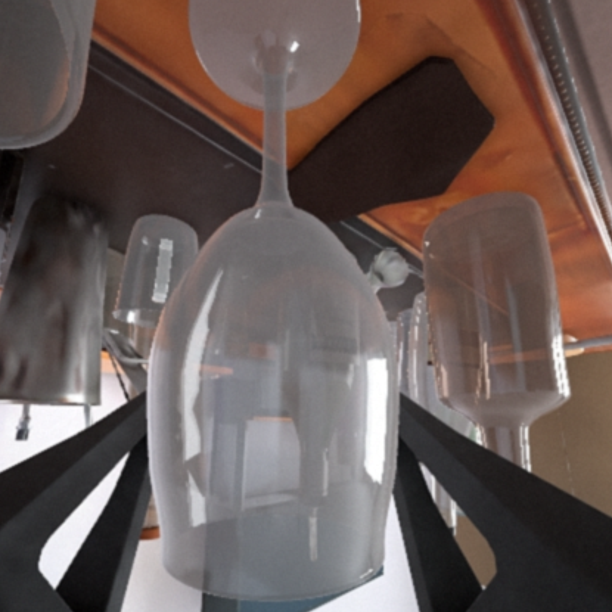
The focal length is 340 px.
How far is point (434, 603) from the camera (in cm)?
8.3
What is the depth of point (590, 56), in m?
0.77
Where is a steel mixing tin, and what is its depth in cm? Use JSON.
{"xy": [36, 310], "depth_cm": 25.3}
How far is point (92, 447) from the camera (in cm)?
7.3
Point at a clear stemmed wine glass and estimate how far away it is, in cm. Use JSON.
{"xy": [227, 350], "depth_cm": 7.6}
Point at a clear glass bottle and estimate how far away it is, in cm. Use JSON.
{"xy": [502, 359], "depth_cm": 22.6}
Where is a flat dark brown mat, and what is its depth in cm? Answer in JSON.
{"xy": [336, 174], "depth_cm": 23.4}
